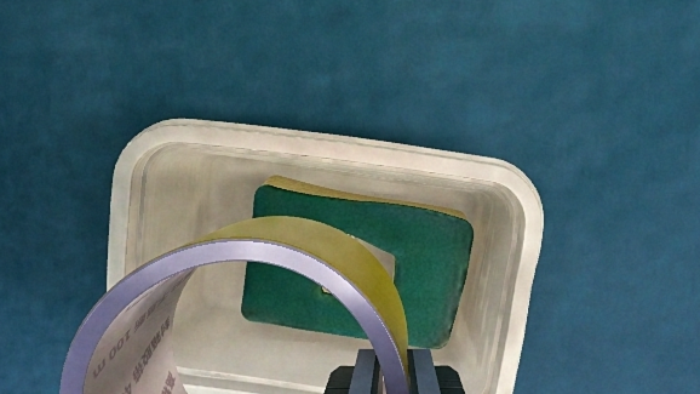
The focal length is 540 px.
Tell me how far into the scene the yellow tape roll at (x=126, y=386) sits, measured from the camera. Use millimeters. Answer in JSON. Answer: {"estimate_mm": 164}
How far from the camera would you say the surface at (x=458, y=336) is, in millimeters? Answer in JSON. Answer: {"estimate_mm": 282}
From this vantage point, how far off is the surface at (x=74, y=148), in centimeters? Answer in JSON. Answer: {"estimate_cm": 30.0}
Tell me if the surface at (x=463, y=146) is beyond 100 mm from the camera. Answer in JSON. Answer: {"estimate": true}
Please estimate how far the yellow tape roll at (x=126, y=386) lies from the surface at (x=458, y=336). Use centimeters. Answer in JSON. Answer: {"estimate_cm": 17.2}
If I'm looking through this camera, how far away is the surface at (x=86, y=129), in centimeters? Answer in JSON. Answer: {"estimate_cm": 29.8}
